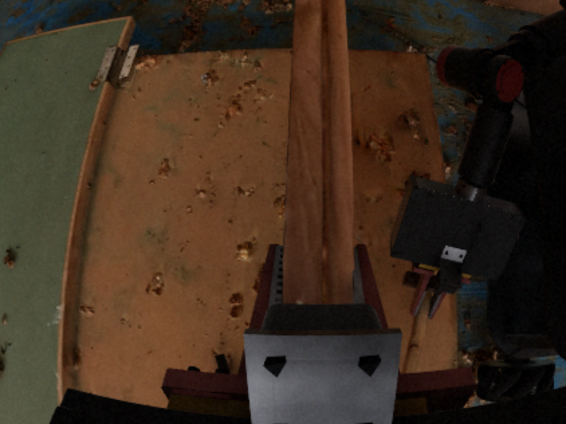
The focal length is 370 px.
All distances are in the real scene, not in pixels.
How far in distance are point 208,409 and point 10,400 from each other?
68.4 cm

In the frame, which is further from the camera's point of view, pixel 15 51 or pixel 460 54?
pixel 15 51

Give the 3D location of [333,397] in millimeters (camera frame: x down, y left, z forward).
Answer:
(34, -9, 62)

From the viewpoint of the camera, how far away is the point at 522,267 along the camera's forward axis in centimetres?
54.2

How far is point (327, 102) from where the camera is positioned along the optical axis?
160 mm

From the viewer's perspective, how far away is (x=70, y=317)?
538mm

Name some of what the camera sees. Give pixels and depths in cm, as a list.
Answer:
- wooden trim strip [307, 118]: 14.6 cm
- green hinged door [58, 128]: 62.3 cm

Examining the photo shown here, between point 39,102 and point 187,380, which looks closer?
point 187,380

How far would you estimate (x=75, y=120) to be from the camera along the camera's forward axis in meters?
0.62

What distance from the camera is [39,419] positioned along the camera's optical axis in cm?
47.2

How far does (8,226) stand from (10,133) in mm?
209

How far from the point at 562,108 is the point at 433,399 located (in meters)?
0.56

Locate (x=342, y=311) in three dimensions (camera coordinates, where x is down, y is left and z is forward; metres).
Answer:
(0.020, -0.012, 0.072)

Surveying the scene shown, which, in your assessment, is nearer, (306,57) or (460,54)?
(306,57)

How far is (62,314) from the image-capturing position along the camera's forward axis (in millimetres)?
523

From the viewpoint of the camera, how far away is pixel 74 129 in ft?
2.03

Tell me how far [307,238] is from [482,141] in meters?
0.29

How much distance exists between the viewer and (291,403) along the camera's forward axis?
0.205ft
